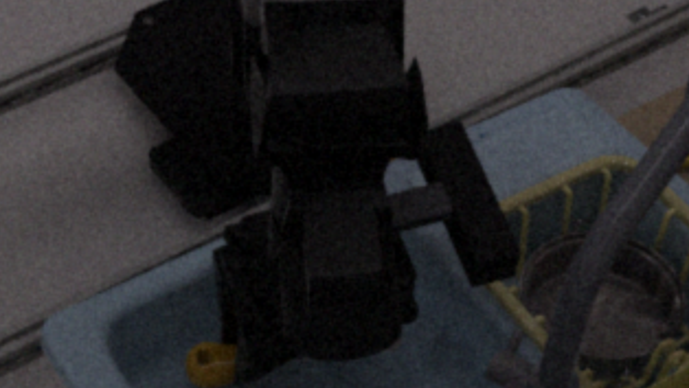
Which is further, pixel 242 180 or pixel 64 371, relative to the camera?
pixel 242 180

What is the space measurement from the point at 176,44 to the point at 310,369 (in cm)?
32.3

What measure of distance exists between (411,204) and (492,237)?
47mm

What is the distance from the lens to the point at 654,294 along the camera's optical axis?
1.070 meters

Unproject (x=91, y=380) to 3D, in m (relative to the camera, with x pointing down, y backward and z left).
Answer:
(0.105, -0.952, 0.143)

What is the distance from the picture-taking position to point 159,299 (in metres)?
0.999

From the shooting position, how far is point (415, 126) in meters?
0.816

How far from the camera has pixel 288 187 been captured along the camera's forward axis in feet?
2.782

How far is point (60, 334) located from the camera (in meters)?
0.974

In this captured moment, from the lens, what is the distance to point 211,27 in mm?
1267

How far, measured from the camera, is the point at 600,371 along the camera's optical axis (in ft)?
3.346

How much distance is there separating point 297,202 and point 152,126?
435 millimetres

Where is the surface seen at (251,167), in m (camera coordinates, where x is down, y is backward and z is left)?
(-0.018, -1.170, 0.064)

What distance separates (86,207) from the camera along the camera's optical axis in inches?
46.12

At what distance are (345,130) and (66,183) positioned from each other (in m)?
0.441

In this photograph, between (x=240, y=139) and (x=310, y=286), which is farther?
(x=240, y=139)

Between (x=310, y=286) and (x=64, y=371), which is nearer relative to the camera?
(x=310, y=286)
